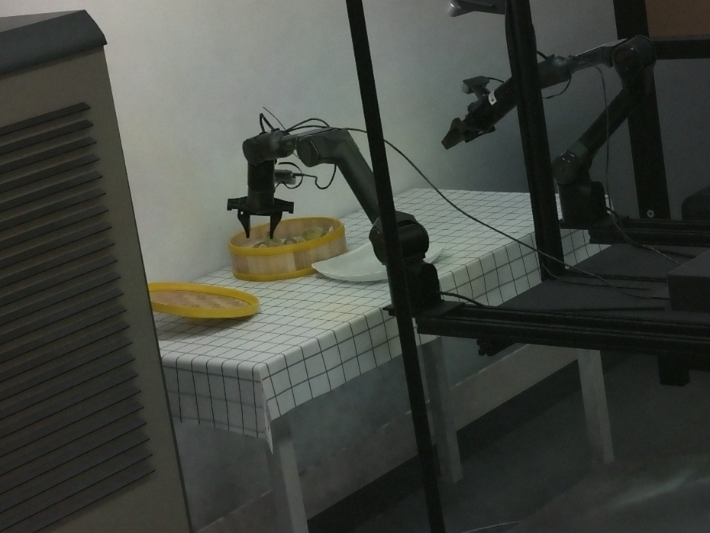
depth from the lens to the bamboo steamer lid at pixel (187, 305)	374 cm
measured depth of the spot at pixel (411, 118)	457 cm
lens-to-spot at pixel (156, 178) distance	392 cm
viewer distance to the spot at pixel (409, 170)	457 cm
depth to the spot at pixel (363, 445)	447 cm
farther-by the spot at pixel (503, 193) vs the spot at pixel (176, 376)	88 cm
